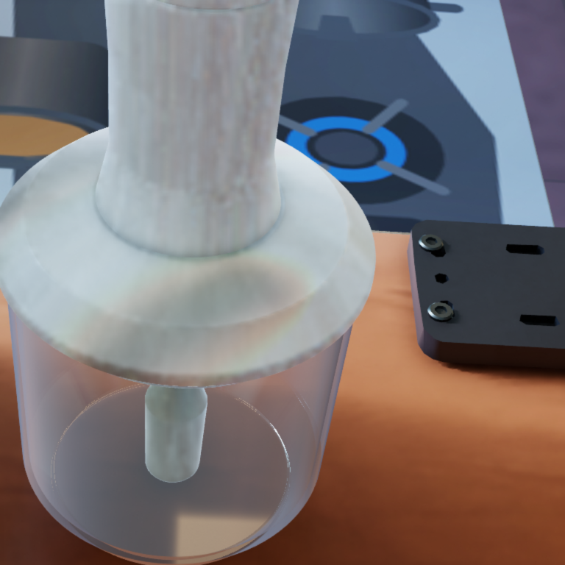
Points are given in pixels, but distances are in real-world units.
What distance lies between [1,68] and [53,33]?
41 millimetres

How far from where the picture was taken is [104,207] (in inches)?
15.50

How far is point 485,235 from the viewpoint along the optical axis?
1.879 ft

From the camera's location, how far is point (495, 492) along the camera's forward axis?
492mm

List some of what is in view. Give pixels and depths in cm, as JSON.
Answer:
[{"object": "chopper lid", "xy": [71, 262], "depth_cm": 38.8}, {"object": "stick blender", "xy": [184, 128], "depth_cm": 36.2}]

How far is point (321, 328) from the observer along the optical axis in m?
0.390

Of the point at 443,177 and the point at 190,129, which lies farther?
the point at 443,177

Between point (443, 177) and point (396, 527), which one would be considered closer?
point (396, 527)

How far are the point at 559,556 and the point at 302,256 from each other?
15.0 centimetres

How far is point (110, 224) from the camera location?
0.392m

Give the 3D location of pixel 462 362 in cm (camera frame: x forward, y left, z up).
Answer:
(53.3, -6.6, -2.9)

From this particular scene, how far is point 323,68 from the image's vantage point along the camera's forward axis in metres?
0.748

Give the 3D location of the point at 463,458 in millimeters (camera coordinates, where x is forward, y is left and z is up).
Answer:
(502, -63, -61)

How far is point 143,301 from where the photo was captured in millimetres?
379

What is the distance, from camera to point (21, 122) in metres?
0.691

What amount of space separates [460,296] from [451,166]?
16.4cm

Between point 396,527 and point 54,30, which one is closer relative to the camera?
point 396,527

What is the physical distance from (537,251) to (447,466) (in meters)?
0.115
